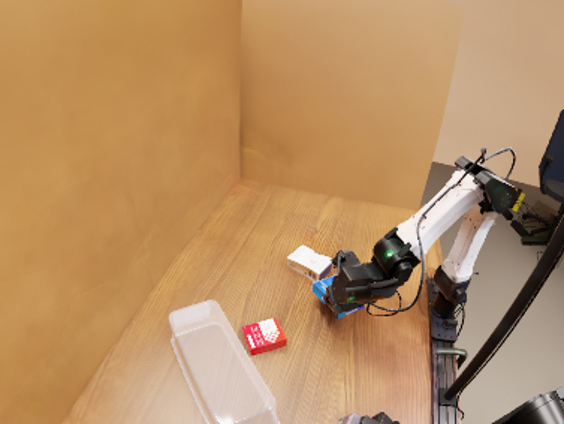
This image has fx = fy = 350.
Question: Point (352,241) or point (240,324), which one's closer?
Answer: point (240,324)

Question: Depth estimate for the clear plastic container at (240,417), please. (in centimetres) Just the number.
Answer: 52.6

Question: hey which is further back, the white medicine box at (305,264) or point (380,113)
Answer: point (380,113)

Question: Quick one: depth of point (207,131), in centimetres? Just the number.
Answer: 105.8

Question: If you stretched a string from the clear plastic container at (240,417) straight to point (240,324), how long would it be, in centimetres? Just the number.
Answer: 30.7

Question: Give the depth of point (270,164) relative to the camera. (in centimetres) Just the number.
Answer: 136.1

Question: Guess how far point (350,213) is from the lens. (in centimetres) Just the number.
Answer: 127.1

